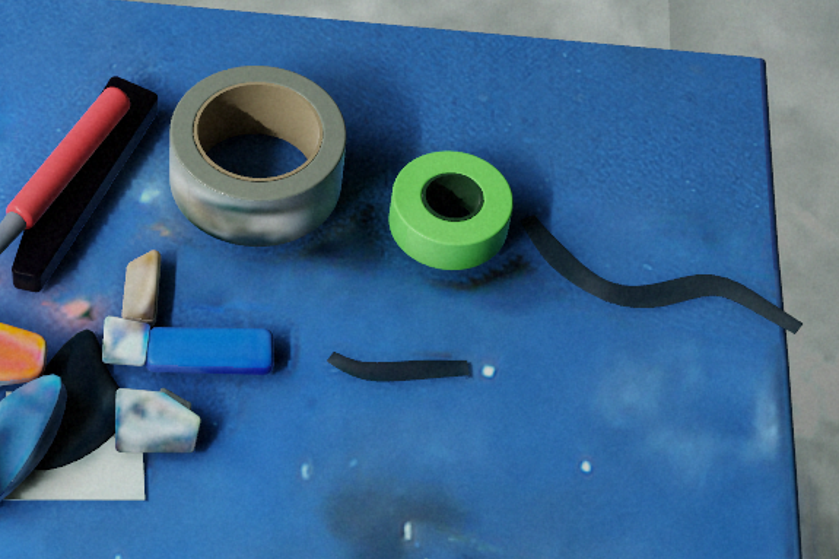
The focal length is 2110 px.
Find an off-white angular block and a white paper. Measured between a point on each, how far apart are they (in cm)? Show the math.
Off-white angular block: pixel (139, 429), depth ≈ 116.2 cm
White paper: pixel (126, 477), depth ≈ 115.5 cm
Gap in the image plane ≈ 2.7 cm
Depth gap = 116.2 - 115.5 = 0.7 cm
Distance = √(gap in the image plane² + depth gap²) = √(2.7² + 0.7²) = 2.8 cm
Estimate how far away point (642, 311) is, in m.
1.219
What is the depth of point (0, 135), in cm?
130.7
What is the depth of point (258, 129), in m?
1.300
